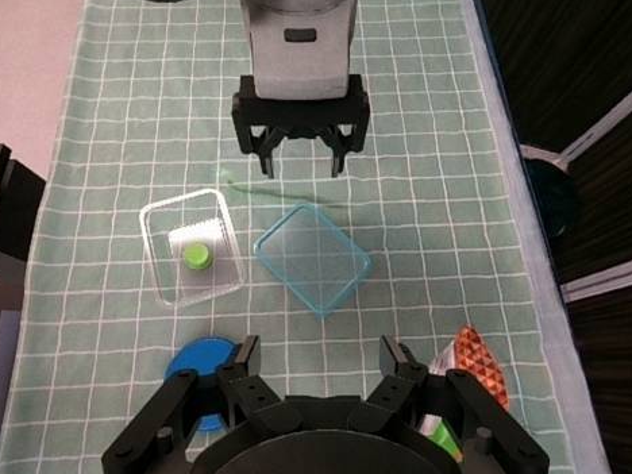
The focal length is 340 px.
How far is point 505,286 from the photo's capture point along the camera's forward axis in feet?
1.50

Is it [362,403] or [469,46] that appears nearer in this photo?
[362,403]

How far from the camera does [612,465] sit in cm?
71.7

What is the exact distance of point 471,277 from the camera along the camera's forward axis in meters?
0.46

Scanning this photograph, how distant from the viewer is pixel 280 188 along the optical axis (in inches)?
20.00

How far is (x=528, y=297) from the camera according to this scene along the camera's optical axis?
1.471 feet

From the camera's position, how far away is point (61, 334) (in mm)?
421

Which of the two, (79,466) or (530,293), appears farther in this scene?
(530,293)

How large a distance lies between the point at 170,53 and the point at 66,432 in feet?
1.91

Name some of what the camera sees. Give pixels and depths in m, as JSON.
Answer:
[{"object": "clear plastic container", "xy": [174, 219], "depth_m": 0.467}]

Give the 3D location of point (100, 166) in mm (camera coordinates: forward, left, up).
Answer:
(515, 320, 101)

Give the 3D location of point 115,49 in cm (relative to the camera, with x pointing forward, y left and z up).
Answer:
(59.9, 33.6, 31.0)

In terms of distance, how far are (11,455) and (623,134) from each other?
1379mm

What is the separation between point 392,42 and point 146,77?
1.368 feet

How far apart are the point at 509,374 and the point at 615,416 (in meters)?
0.56

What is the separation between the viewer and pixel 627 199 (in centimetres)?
79.4

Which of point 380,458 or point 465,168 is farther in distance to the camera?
point 465,168

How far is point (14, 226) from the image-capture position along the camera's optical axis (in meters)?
0.51
